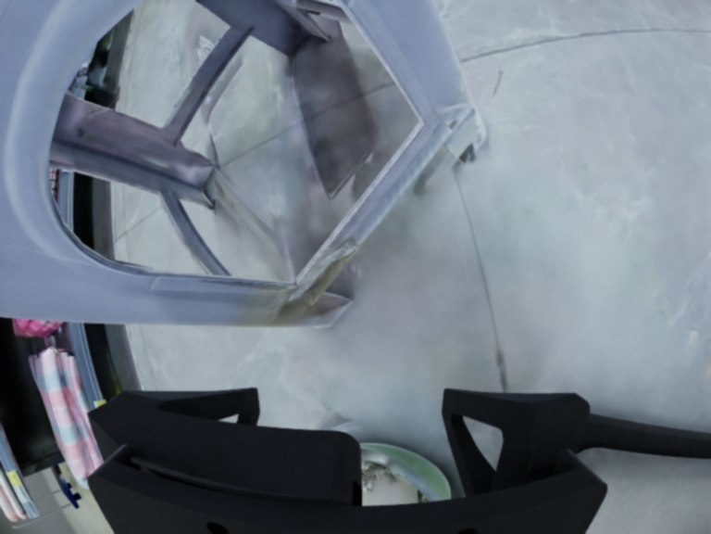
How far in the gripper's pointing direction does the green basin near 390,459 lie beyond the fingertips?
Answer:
19.8 cm
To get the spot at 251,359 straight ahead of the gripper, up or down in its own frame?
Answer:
Down
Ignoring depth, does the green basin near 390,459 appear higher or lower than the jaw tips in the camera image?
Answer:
Lower
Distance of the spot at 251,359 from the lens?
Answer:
52.8 cm
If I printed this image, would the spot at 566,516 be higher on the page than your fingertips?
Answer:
No
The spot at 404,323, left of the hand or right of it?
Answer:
Right
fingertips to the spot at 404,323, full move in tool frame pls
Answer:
Right by 7.0 cm, down by 3.1 cm and forward by 28.7 cm
